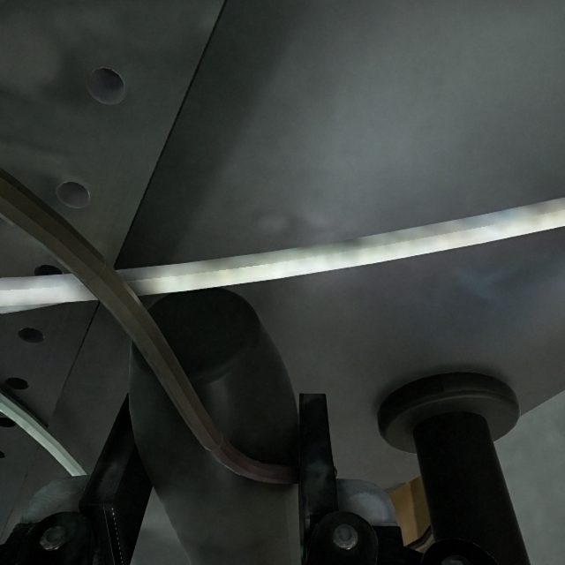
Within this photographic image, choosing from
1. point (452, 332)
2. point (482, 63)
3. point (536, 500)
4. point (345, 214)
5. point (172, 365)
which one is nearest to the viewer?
point (172, 365)

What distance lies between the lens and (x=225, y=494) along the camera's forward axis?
110mm

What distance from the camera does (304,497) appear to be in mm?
105

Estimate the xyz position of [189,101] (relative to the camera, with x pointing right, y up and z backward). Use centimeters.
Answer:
(-1.9, 3.7, -10.7)

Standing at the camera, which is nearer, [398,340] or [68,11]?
[68,11]

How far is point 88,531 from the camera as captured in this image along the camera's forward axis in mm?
95

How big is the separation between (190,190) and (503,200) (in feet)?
0.251

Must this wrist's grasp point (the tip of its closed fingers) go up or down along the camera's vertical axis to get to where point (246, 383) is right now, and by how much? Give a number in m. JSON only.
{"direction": "up", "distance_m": 0.018}

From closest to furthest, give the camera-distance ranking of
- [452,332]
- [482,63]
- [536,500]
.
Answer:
[482,63] → [452,332] → [536,500]

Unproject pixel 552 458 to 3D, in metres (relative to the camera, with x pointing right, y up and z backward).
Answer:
(0.619, -0.404, -1.196)

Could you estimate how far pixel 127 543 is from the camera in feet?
0.370

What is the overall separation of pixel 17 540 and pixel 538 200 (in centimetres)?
13.6

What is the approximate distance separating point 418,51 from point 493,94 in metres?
0.020

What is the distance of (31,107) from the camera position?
89 millimetres

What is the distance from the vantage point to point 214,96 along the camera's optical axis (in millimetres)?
106

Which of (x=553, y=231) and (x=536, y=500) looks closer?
(x=553, y=231)

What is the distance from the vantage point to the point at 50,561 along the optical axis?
0.294 ft

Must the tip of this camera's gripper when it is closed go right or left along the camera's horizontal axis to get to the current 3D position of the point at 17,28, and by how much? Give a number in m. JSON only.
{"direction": "left", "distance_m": 0.026}

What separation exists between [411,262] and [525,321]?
4.9 cm

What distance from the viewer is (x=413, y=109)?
0.110 metres

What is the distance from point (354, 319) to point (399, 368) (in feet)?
0.110

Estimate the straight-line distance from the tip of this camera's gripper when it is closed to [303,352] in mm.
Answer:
41

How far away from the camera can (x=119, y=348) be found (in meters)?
0.167

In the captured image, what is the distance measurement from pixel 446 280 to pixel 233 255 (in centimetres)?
6.1

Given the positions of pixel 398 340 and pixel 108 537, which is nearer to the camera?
pixel 108 537

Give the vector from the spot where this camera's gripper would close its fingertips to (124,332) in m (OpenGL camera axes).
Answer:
(-0.034, 0.021, -0.021)

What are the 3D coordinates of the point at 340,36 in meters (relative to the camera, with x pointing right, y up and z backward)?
(0.011, 0.046, -0.098)
